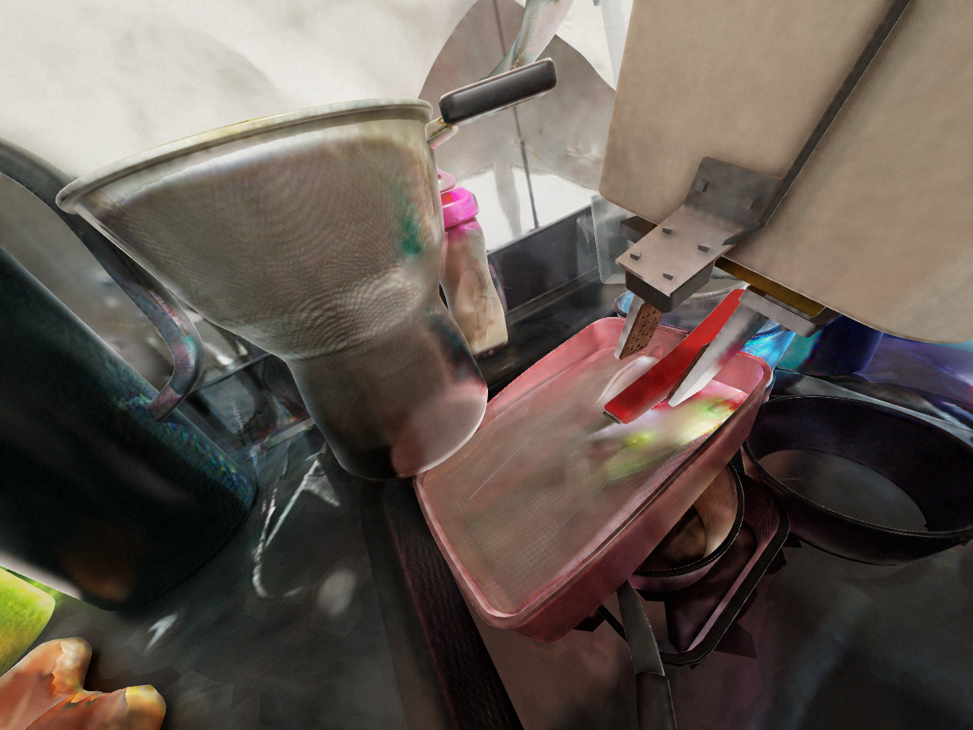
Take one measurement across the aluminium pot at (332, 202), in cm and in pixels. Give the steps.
Real size ≈ 19.3 cm
Opposite edges: (300, 108), (376, 480)
Size in pixels = sqrt((376 - 300)^2 + (480 - 108)^2) = 380 px
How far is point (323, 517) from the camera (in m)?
0.218
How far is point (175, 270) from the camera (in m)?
0.125
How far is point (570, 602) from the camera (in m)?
0.154
